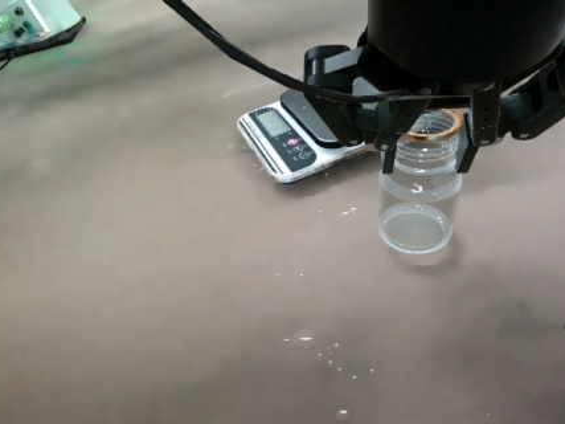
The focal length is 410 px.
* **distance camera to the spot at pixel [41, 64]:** 86.6 cm.
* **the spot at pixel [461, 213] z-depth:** 35.0 cm.
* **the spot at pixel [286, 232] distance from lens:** 37.0 cm.
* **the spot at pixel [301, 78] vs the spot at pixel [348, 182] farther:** The spot at pixel [301, 78].
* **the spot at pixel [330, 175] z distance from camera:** 41.7 cm.
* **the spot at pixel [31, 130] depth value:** 63.0 cm.
